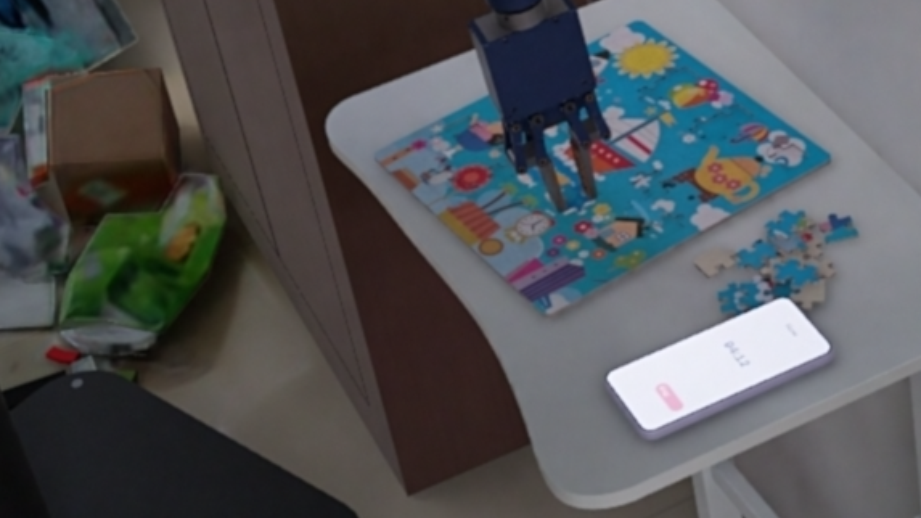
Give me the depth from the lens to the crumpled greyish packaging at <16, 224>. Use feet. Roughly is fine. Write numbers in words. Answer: Eleven feet.
